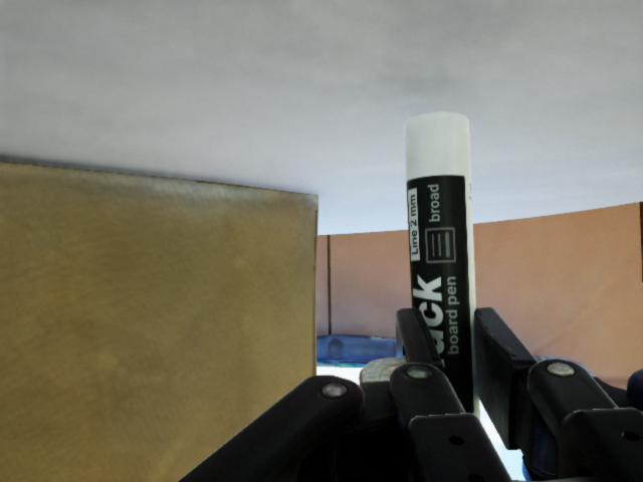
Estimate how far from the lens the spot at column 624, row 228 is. 1.624 m
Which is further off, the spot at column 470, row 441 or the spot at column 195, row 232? The spot at column 195, row 232
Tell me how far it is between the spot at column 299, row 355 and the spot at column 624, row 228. 1.502 m
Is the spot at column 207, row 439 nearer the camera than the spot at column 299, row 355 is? Yep
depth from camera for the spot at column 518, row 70 0.157 m
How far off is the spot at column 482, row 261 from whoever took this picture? 1.711 m
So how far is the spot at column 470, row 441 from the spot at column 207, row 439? 0.281 m
